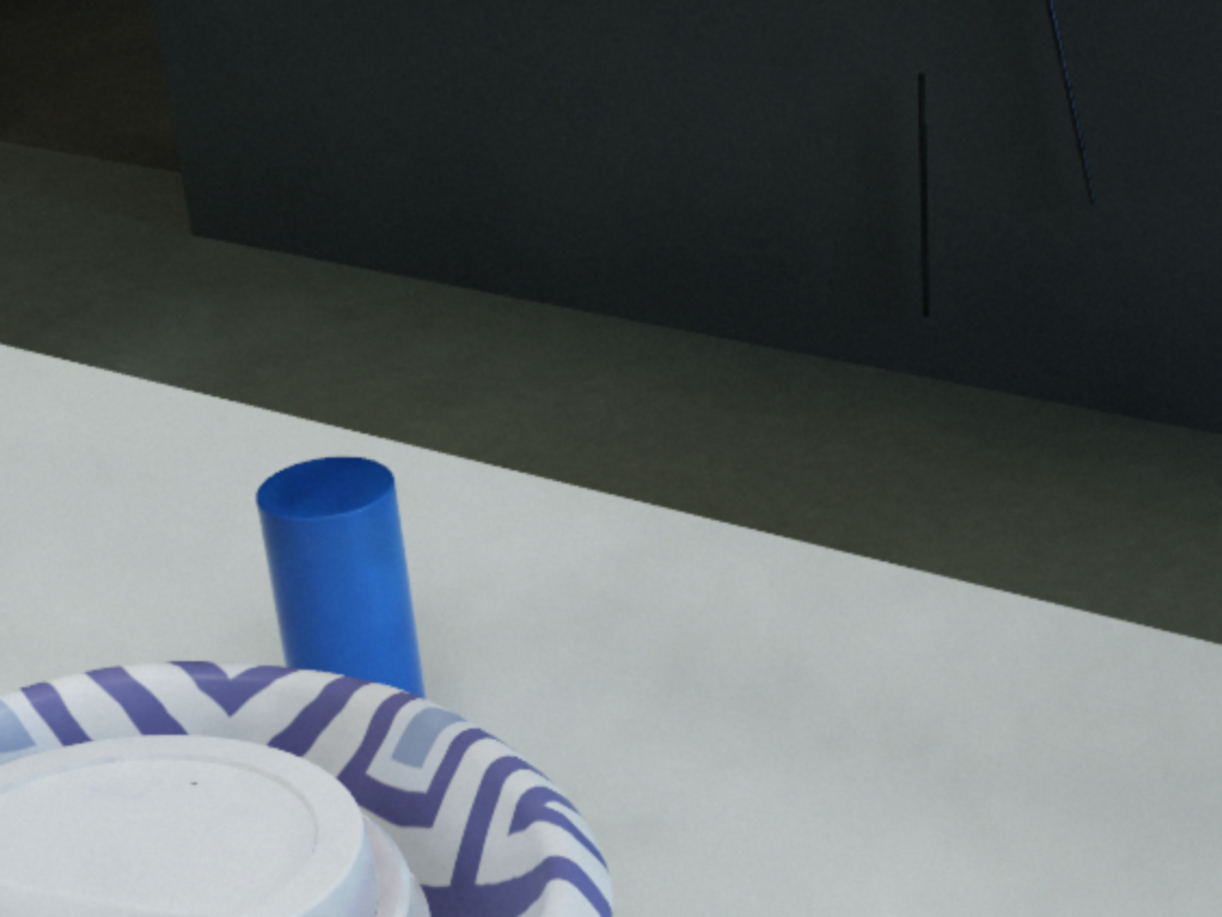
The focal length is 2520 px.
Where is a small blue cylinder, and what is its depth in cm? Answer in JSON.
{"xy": [356, 592], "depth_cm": 52.3}
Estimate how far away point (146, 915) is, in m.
0.374
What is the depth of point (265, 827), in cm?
39.4
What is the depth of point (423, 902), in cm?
40.2
